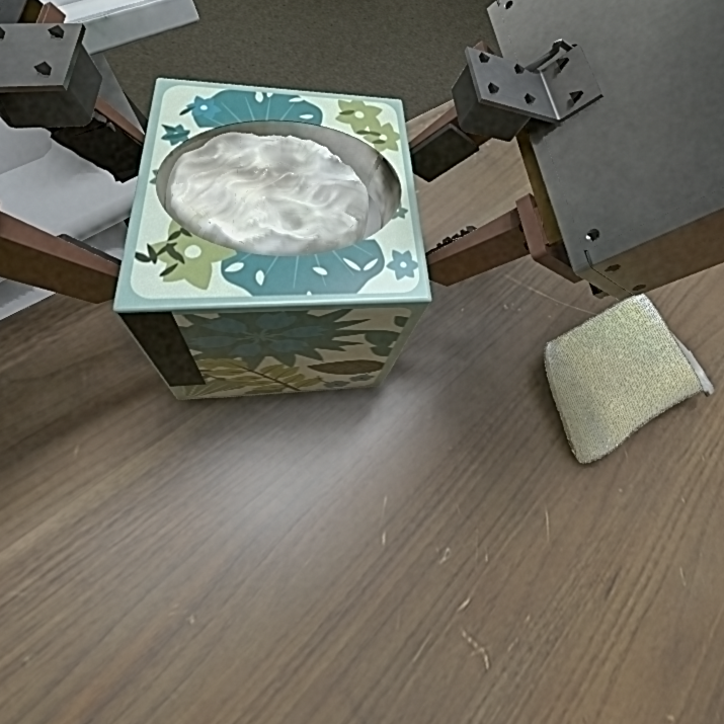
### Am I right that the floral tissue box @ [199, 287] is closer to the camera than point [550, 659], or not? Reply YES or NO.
YES

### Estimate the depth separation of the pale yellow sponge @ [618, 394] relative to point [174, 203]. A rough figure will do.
~12 centimetres

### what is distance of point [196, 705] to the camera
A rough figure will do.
~27 centimetres

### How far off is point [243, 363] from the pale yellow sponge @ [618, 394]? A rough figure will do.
~23 centimetres

